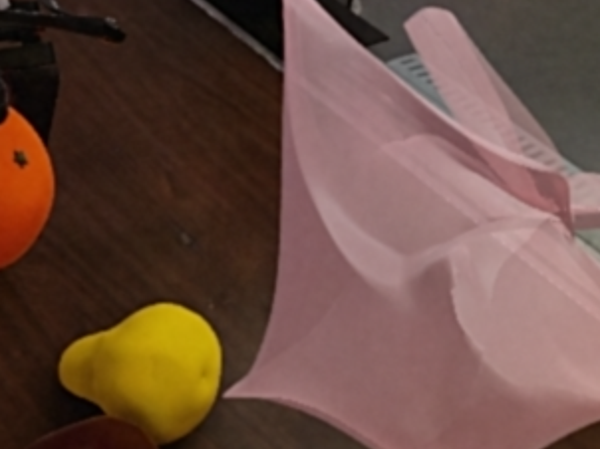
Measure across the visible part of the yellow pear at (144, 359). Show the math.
Real size ≈ 6.6 cm
Edges: (101, 333), (212, 401)
Size in the image = sqrt((212 - 101)^2 + (401 - 333)^2) = 130 px
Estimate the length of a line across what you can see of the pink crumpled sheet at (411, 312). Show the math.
Real size ≈ 19.1 cm
Edges: (347, 432), (522, 105)
Size in the image = sqrt((522 - 347)^2 + (432 - 105)^2) = 371 px
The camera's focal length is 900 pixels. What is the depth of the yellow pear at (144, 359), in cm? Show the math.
Depth = focal length * real size / size in the image = 900 * 6.6 / 130 = 45.7 cm
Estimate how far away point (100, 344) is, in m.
0.45
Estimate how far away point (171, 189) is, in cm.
62.3
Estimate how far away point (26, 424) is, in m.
0.47
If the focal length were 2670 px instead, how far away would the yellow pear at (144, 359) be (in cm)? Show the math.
Depth = focal length * real size / size in the image = 2670 * 6.6 / 130 = 135.6 cm
